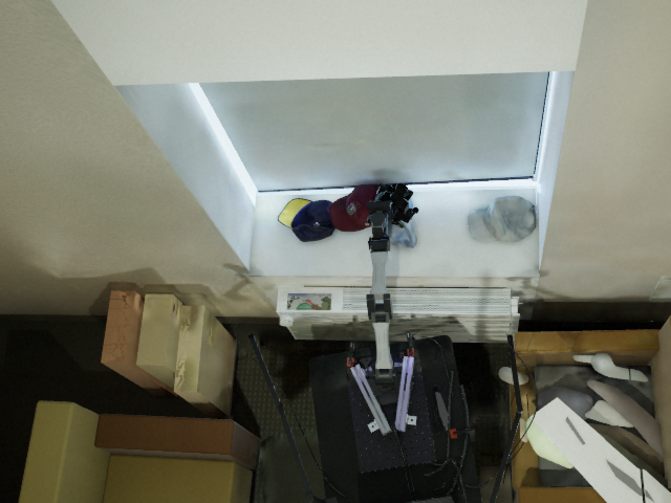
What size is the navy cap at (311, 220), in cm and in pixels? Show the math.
Physical span ~ 23.2 cm
Opposite edges: (278, 220), (331, 220)
Span in the image = 331 - 278 = 53 px
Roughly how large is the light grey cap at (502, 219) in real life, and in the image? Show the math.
Physical span ~ 28.6 cm
Opposite edges: (467, 219), (536, 219)
Span in the image = 536 - 467 = 69 px
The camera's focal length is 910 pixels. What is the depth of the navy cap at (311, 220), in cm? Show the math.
Distance from the camera = focal length * physical span / span in the image = 910 * 23.2 / 53 = 398.3 cm
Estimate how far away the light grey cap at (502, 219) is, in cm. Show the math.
Distance from the camera = focal length * physical span / span in the image = 910 * 28.6 / 69 = 377.2 cm
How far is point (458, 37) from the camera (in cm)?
216.4
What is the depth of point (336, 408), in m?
3.686
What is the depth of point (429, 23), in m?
2.118
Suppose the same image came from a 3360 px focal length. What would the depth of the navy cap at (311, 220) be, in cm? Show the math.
Distance from the camera = focal length * physical span / span in the image = 3360 * 23.2 / 53 = 1470.8 cm
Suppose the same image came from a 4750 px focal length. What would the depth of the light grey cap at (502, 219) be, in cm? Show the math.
Distance from the camera = focal length * physical span / span in the image = 4750 * 28.6 / 69 = 1968.8 cm
